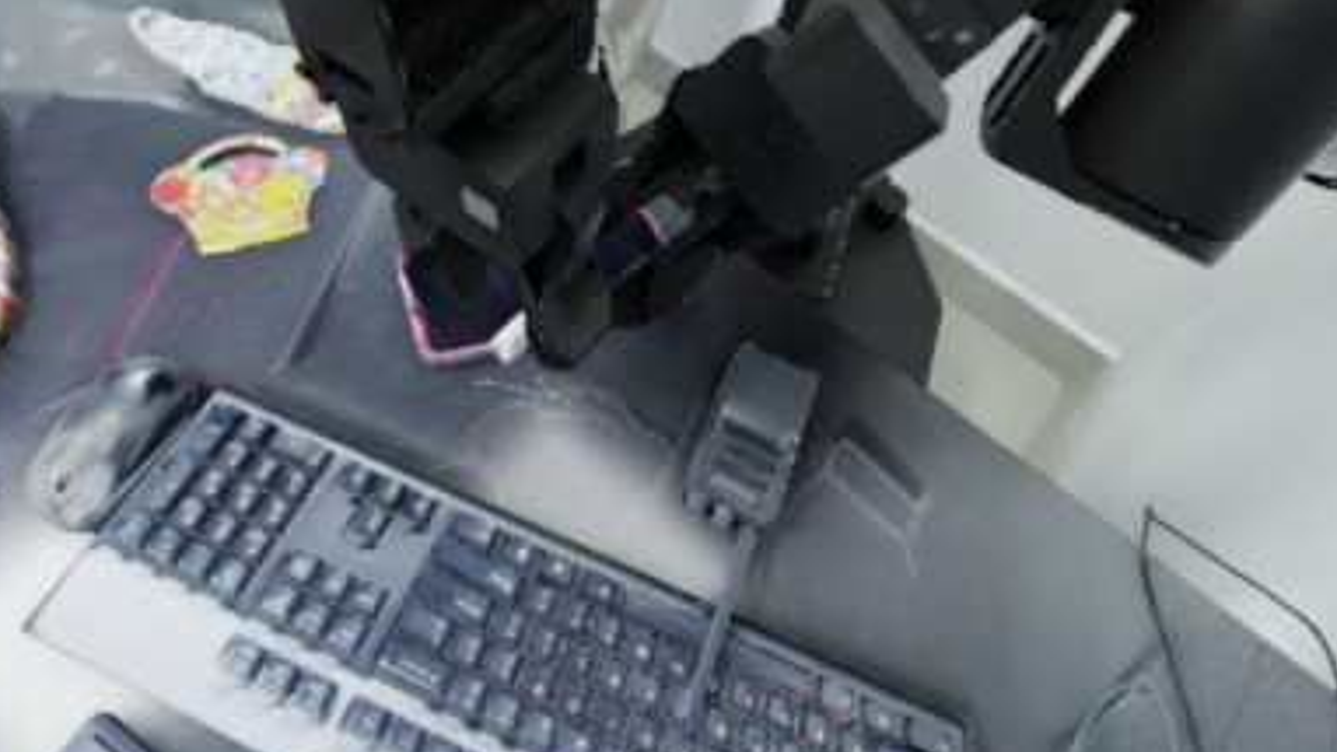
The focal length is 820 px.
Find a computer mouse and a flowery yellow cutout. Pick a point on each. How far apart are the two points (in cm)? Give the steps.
Computer mouse: at (110, 410), depth: about 45.9 cm
Flowery yellow cutout: at (204, 204), depth: about 56.0 cm
Offset across the image: about 12.7 cm
Depth offset = 56.0 - 45.9 = 10.1 cm
Total distance = sqrt(offset across the image^2 + depth offset^2) = sqrt(12.7^2 + 10.1^2) = 16.2 cm
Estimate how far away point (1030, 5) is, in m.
0.26
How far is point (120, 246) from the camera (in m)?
0.55
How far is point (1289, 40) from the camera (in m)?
0.26
